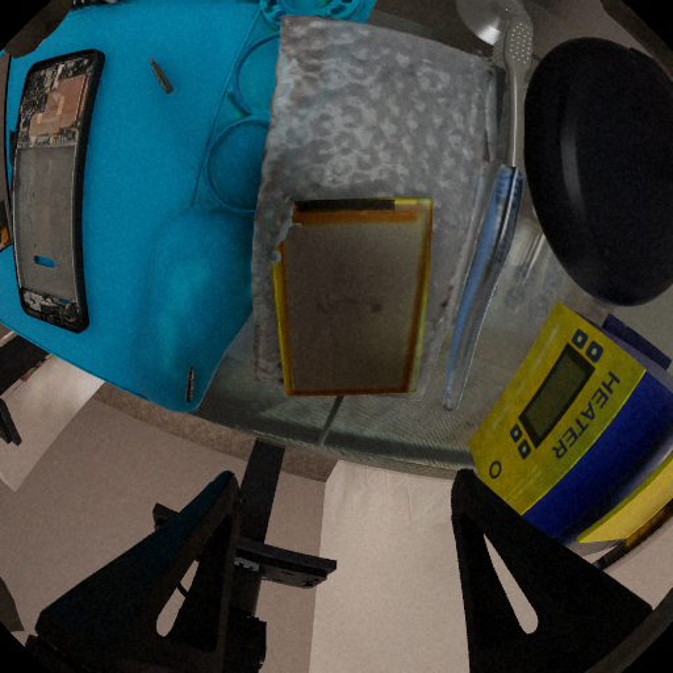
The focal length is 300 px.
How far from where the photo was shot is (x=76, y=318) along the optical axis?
0.137 m

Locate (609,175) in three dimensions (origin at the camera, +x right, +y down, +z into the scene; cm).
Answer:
(11.7, -6.9, 7.9)

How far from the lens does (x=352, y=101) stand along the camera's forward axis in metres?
0.088

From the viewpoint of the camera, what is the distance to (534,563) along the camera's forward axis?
0.137 feet

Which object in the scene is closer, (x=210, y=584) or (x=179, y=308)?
(x=210, y=584)

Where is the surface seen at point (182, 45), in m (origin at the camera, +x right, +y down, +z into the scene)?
(-0.069, -0.129, 0.077)

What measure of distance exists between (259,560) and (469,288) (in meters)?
0.322

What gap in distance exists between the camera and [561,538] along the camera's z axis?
0.289 ft

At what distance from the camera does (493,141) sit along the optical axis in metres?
0.096

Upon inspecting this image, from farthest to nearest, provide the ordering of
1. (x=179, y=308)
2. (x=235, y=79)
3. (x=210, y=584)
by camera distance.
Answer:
(x=179, y=308) > (x=235, y=79) > (x=210, y=584)

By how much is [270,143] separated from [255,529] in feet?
1.194

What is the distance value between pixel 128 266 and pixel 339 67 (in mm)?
134

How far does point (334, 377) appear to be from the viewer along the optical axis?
142 millimetres

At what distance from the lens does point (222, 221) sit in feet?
0.365

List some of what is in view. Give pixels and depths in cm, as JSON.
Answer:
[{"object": "bubble wrap pouch", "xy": [347, 137], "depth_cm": 9.5}, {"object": "grey battery", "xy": [356, 255], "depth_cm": 11.5}]

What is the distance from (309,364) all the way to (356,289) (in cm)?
4.2

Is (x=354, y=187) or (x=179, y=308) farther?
(x=179, y=308)

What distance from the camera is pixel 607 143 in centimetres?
7.3
